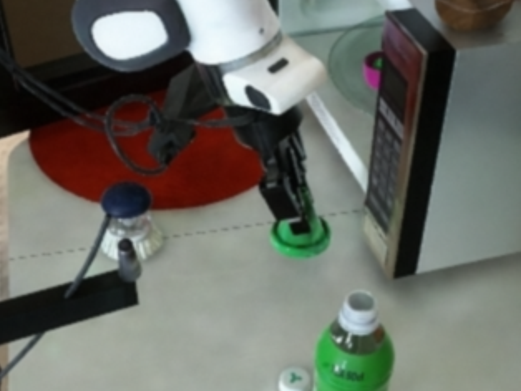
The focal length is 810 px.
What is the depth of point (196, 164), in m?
1.095
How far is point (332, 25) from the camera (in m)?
1.268
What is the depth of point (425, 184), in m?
0.833
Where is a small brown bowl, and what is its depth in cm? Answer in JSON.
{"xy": [483, 7], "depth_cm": 75.4}
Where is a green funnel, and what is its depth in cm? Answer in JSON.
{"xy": [297, 246], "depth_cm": 91.4}
